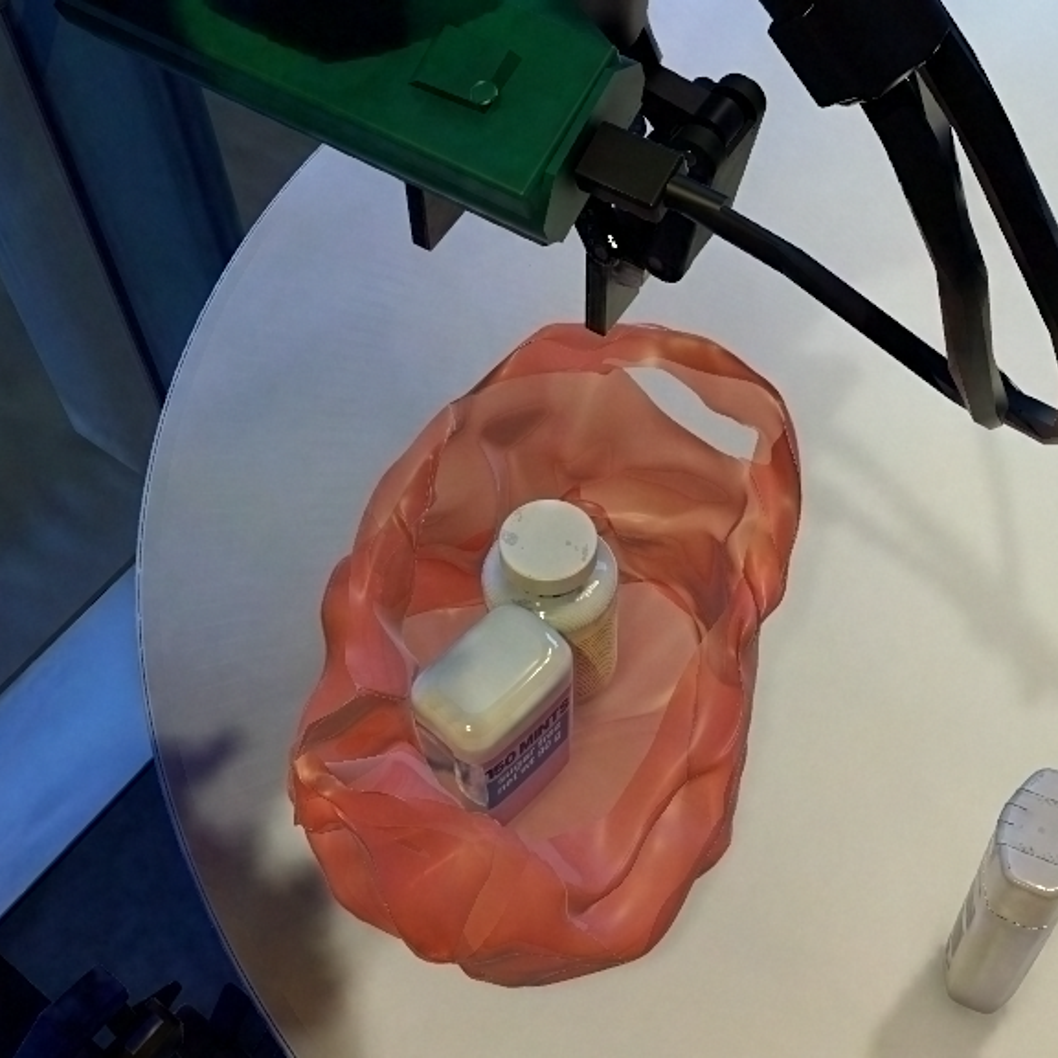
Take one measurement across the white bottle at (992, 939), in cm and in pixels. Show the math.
True size ~ 3.0 cm
Edge pixels: (957, 918), (1033, 963)
Apparent size = sqrt((1033 - 957)**2 + (963 - 918)**2) = 88 px
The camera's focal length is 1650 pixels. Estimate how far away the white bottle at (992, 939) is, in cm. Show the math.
Depth = focal length * true size / apparent size = 1650 * 3.0 / 88 = 56.2 cm
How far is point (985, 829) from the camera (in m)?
0.672
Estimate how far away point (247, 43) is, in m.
0.346
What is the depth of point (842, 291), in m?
0.305
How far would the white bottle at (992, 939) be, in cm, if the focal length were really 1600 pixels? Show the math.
Depth = focal length * true size / apparent size = 1600 * 3.0 / 88 = 54.5 cm
